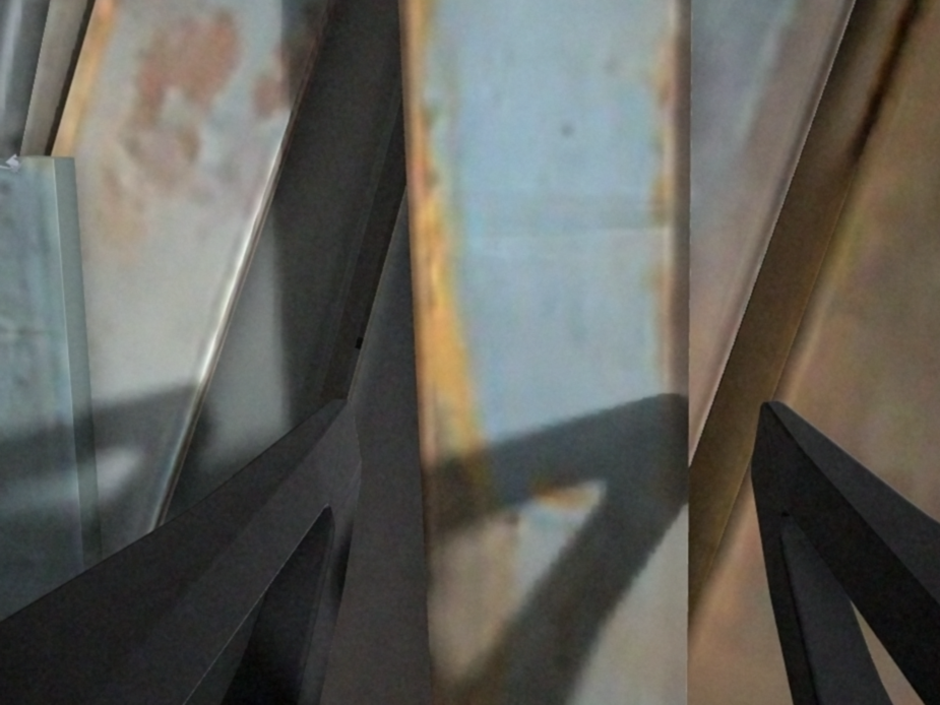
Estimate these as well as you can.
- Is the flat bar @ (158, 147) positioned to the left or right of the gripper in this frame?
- Left
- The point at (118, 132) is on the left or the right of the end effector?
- Left
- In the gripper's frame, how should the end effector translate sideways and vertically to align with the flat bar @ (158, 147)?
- 7.4 cm to the left, 2.2 cm up
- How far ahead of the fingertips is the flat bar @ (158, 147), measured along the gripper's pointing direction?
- About 4.9 cm
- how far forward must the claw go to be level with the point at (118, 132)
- About 5.0 cm
